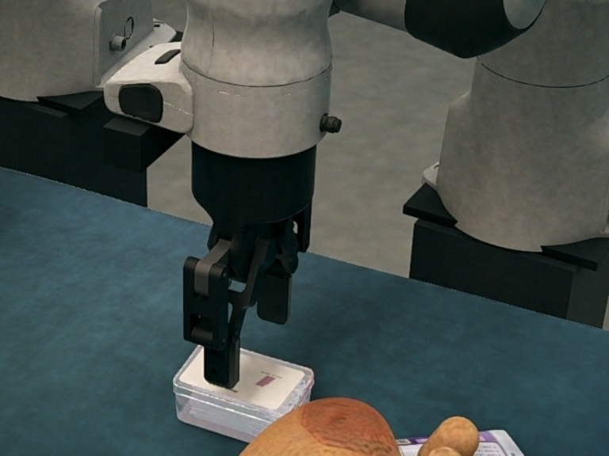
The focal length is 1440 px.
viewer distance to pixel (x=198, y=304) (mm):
851
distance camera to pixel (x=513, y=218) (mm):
1161
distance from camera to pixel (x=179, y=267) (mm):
1127
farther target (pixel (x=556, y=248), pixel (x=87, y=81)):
pixel (x=87, y=81)
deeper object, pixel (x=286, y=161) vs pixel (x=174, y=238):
pixel (x=174, y=238)
